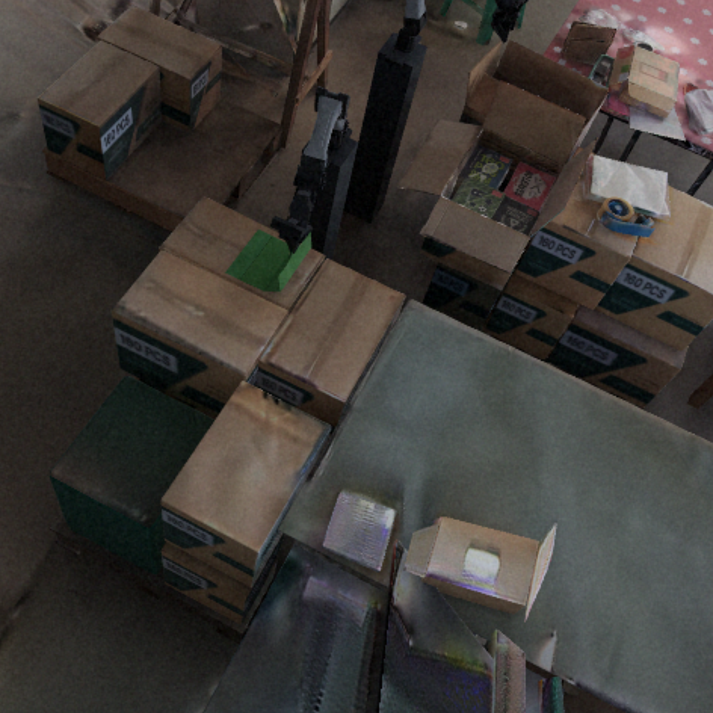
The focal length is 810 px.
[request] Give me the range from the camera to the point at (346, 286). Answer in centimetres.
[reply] About 250 cm
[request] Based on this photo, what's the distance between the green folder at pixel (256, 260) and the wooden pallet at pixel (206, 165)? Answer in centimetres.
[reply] About 122 cm
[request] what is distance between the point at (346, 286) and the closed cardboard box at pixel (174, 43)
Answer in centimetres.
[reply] About 167 cm
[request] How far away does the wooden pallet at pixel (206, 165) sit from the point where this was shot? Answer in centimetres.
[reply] About 353 cm
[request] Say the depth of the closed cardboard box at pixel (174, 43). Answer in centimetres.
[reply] About 349 cm
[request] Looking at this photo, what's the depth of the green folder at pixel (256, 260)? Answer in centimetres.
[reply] About 249 cm
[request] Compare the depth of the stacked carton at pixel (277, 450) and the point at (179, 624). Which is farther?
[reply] The point at (179, 624)
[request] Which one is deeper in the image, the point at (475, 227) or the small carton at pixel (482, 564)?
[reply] The point at (475, 227)
